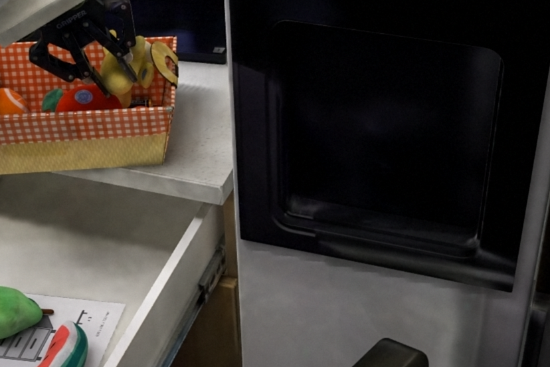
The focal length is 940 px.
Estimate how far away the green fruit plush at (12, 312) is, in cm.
115.1
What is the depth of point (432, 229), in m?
0.934
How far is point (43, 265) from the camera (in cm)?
127.5
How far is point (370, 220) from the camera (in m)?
0.946
